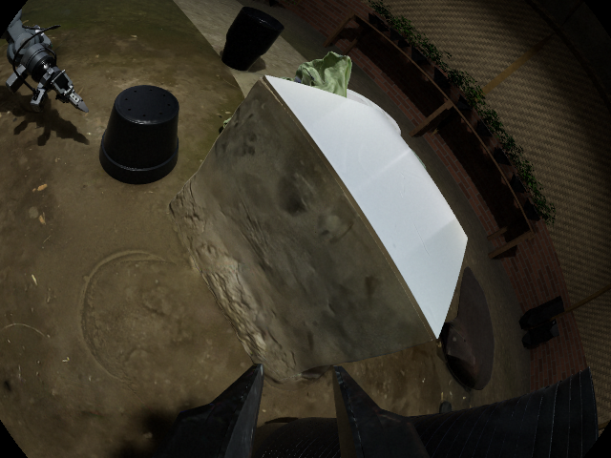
Query: Camera-to-black plastic pot at pixel (139,143) range? Round it. Use a full sentence.
Result: Measured from the camera, the black plastic pot at pixel (139,143) is 41 centimeters away.
Query: I'd like the distance from the camera to the white topped block at pixel (277,224). Round it. Use a full sentence.
Result: The camera's distance to the white topped block at pixel (277,224) comes out to 33 centimeters.
Query: If I'm looking through this camera, how far away is the surface at (258,160)? Round it. Use a full sentence.
Result: The camera depth at the surface at (258,160) is 33 centimeters.
